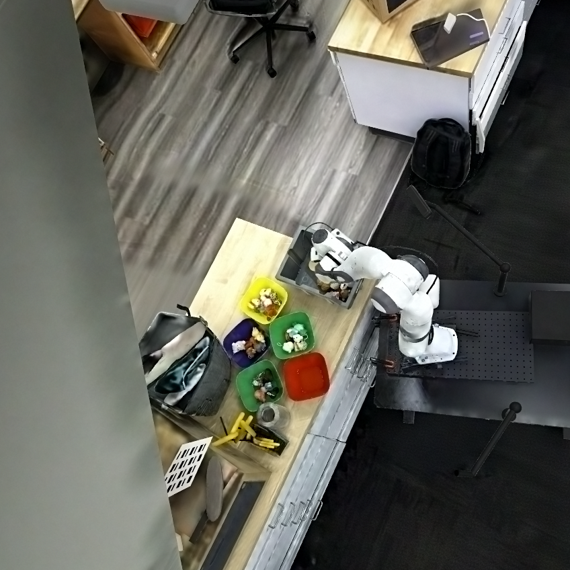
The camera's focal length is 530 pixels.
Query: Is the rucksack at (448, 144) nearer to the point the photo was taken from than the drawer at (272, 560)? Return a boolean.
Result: False
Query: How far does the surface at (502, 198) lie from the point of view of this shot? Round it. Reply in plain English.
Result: The photo places the surface at (502, 198) at a depth of 3.2 metres.
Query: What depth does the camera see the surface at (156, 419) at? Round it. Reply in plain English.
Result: From the lens, the surface at (156, 419) is about 2.1 metres away.
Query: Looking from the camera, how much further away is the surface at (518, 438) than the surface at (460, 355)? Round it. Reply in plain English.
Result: The camera's distance to the surface at (518, 438) is greater than its distance to the surface at (460, 355) by 0.5 metres.
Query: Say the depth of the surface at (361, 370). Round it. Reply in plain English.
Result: The surface at (361, 370) sits 2.7 metres from the camera.
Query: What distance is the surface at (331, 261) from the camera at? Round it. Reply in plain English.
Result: Relative to the camera, the surface at (331, 261) sits at a depth of 2.0 metres.
